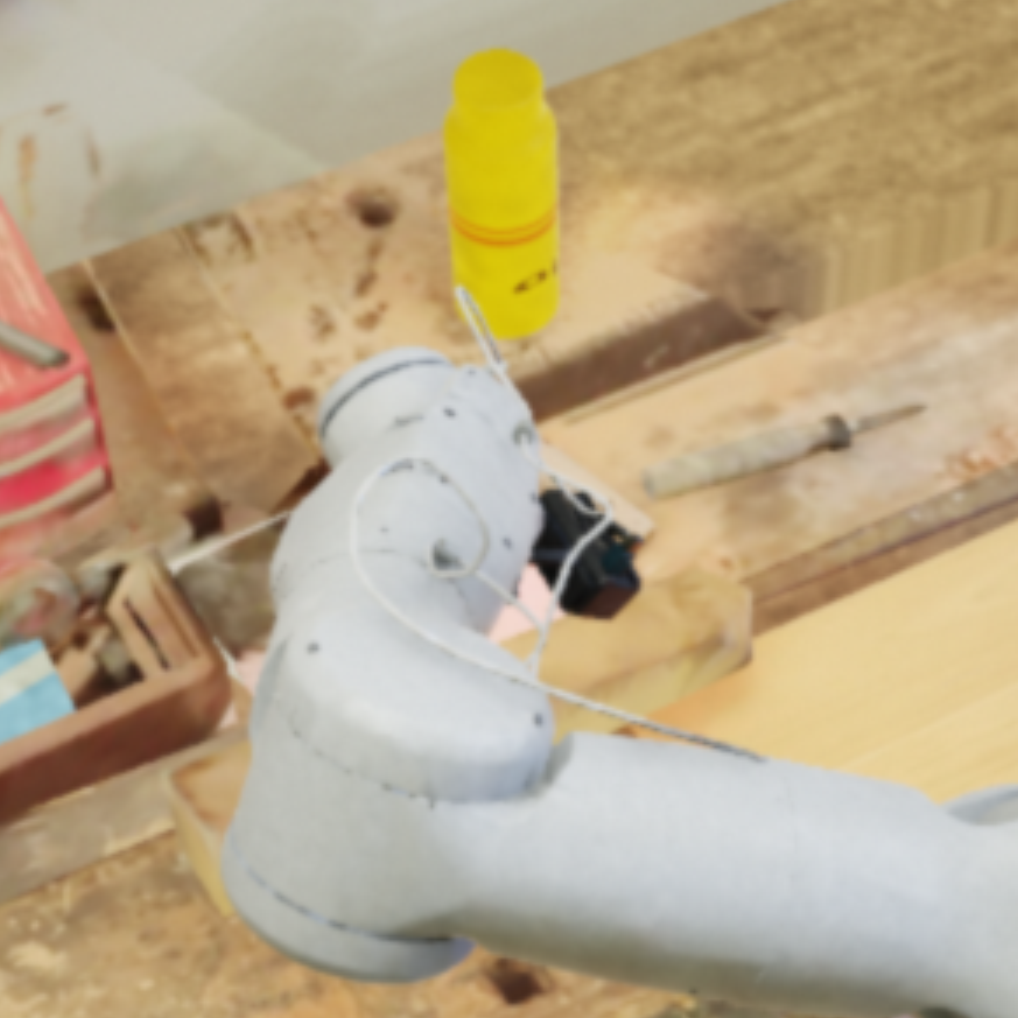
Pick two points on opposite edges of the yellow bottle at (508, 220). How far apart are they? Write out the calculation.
Actual span ≈ 6.9 cm
Edge pixels: (447, 223), (559, 219)
Span in the image = sqrt((559 - 447)^2 + (223 - 219)^2) = 112 px
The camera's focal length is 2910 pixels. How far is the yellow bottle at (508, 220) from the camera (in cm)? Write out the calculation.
Depth = focal length * actual span / span in the image = 2910 * 6.9 / 112 = 179.3 cm
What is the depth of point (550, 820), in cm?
102.1
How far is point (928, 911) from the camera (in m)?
1.066
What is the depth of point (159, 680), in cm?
168.4
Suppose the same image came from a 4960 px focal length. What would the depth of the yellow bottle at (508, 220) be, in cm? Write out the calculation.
Depth = focal length * actual span / span in the image = 4960 * 6.9 / 112 = 305.6 cm
